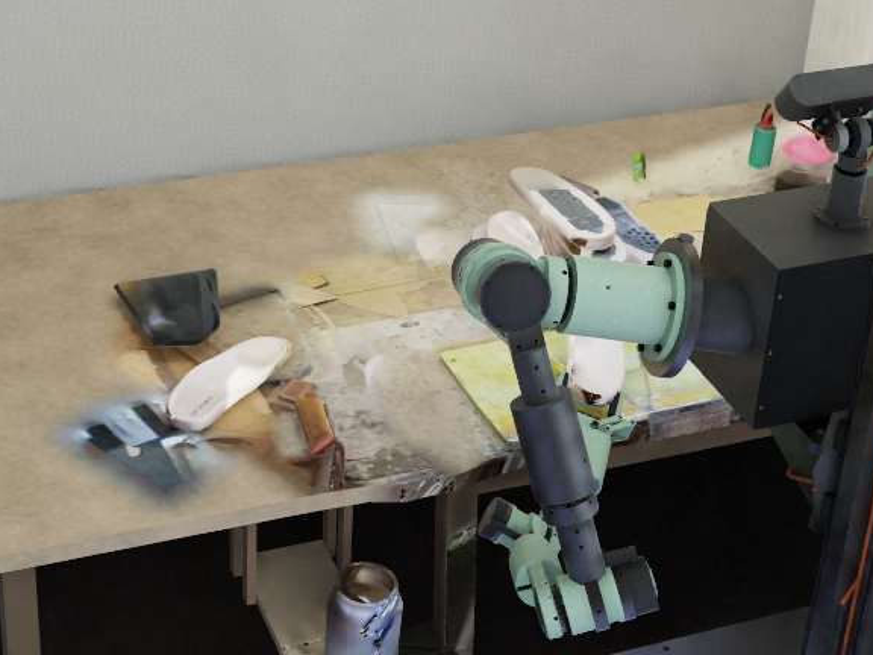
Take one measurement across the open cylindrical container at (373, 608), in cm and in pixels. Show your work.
Real size ~ 10.9 cm
Endpoints: (327, 608), (403, 608)
Size in the image = 403 - 327 = 76 px
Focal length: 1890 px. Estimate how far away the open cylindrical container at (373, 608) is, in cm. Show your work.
Distance = focal length * real size / size in the image = 1890 * 10.9 / 76 = 271.1 cm
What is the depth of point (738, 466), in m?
3.913
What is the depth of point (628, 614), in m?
2.206
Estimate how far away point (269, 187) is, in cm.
349.8
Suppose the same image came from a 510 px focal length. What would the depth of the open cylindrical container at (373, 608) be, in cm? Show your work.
Distance = focal length * real size / size in the image = 510 * 10.9 / 76 = 73.1 cm
